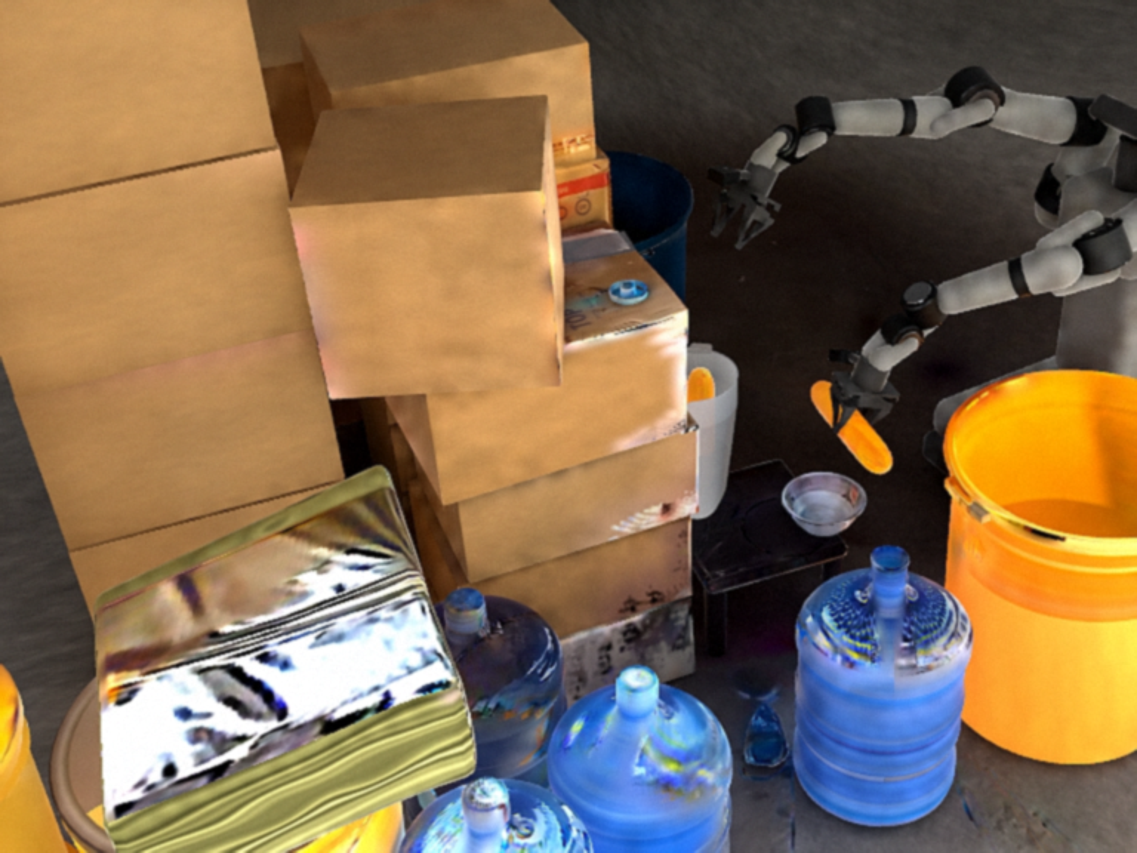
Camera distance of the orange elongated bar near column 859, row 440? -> 2.49 m
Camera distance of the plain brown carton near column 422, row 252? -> 1.97 m
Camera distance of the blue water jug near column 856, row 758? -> 2.31 m
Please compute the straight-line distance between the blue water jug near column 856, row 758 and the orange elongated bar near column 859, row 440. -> 0.52 m
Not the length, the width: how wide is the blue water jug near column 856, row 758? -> 0.26 m
